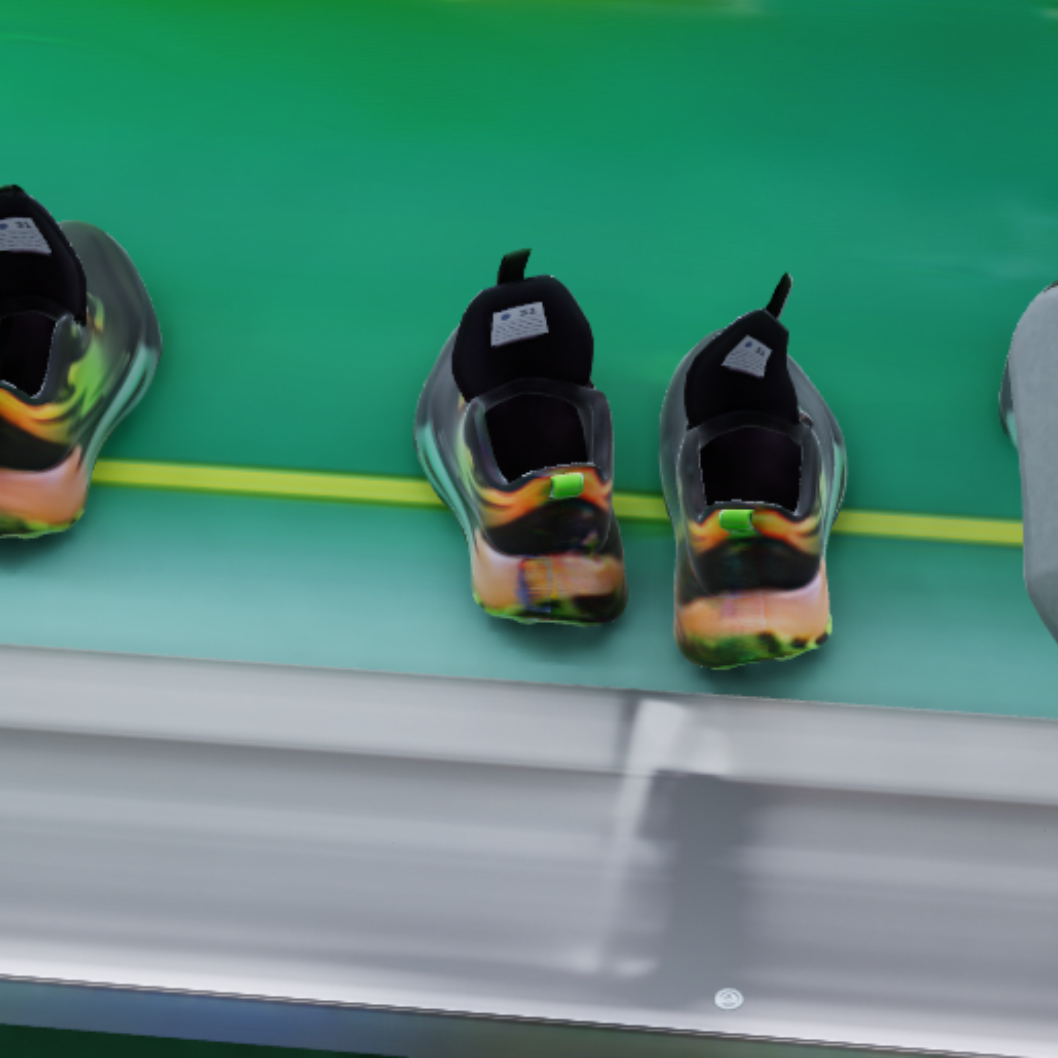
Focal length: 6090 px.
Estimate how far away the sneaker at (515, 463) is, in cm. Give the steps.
Physical size ≈ 18.9 cm
Opposite edges: (497, 271), (531, 624)
Size in the image = sqrt((531 - 497)^2 + (624 - 271)^2) = 355 px
Depth = focal length * physical size / size in the image = 6090 * 18.9 / 355 = 324.2 cm
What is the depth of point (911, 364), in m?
3.427
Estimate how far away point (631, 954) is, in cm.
306.3
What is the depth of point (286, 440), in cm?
340.2
